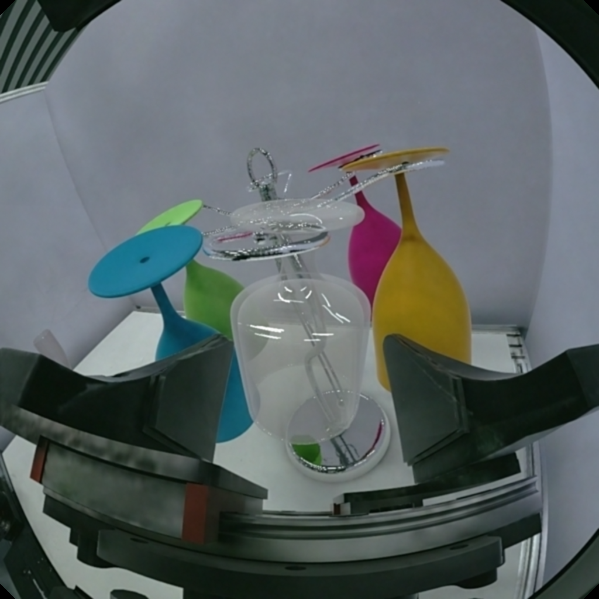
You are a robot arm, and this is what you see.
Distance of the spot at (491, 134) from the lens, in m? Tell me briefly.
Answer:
0.298 metres from the camera.
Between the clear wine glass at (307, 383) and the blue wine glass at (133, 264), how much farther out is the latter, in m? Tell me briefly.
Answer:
0.032 metres farther.
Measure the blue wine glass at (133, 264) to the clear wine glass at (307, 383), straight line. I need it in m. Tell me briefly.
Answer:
About 0.120 metres.
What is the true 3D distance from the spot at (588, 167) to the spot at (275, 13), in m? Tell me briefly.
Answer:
Looks like 0.488 metres.
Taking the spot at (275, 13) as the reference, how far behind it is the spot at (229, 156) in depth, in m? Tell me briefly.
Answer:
Close to 0.194 metres.
